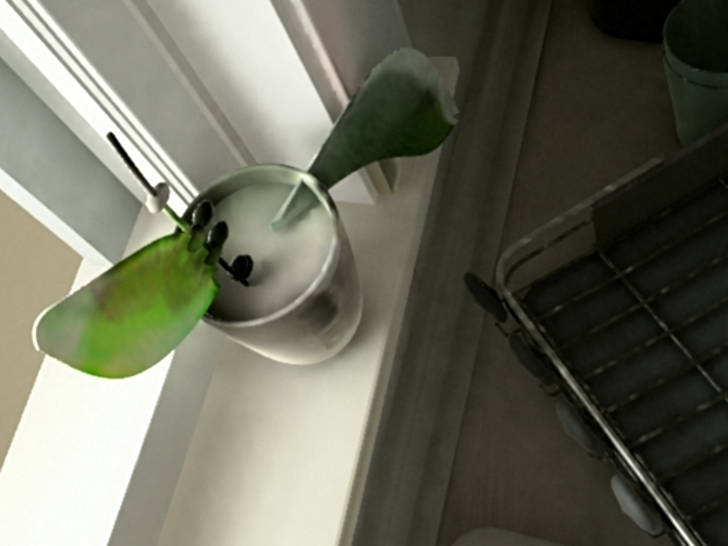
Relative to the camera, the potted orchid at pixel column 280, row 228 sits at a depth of 460 mm.
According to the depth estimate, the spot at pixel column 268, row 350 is 476 mm from the camera.
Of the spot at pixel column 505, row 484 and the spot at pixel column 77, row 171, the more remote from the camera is the spot at pixel column 505, row 484.
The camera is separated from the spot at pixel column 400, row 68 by 491 mm.
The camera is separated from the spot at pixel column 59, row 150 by 522 mm.
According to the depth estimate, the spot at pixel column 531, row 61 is 908 mm from the camera.
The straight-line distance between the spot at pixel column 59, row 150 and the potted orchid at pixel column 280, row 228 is 171 mm.
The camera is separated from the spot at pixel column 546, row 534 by 715 mm.
